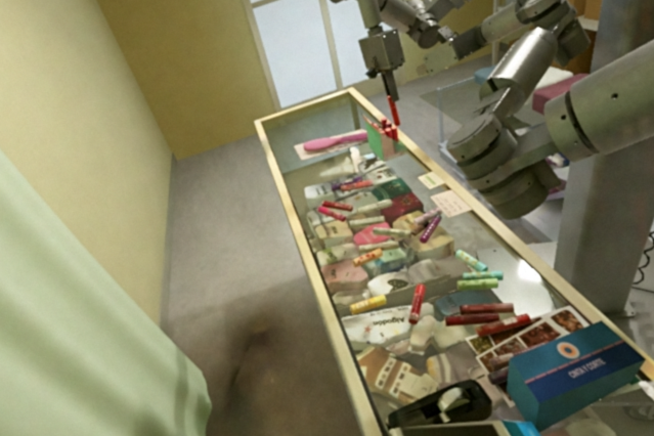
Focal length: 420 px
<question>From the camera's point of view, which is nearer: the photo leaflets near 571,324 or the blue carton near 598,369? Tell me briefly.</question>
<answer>The blue carton, it seems.</answer>
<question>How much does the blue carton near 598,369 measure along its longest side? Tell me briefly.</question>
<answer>I'd guess 163 millimeters.</answer>
